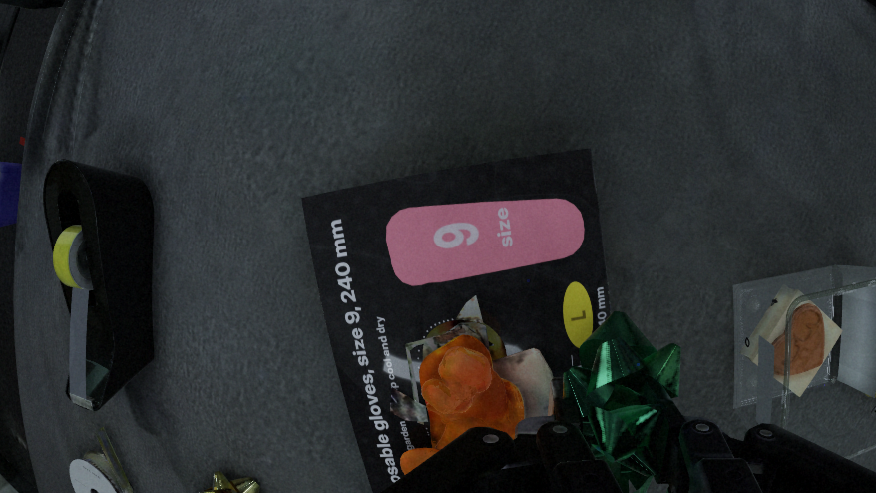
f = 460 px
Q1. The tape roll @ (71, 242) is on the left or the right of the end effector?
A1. Left

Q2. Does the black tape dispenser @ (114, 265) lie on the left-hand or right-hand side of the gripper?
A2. Left

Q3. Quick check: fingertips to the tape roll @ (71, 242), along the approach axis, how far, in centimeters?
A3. 2.6 cm

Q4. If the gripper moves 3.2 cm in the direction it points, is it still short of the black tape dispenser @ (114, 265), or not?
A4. Yes

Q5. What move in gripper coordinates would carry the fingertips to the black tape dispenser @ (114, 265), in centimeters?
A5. Left 27.8 cm / up 4.2 cm / forward 4.8 cm

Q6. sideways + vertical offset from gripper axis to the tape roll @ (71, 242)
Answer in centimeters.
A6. Left 29.5 cm / up 6.0 cm

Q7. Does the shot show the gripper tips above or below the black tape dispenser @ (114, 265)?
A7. Below

